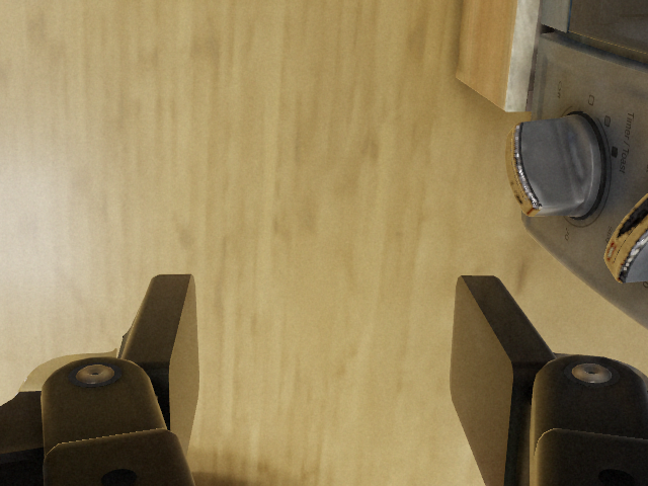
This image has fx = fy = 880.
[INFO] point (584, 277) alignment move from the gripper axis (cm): 9.7 right, 4.4 down
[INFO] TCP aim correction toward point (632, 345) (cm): 18.1 right, 13.4 down
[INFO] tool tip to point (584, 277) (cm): 18.2
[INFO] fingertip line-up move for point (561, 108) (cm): 9.2 right, 1.0 up
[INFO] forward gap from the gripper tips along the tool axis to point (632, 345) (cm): 29.4
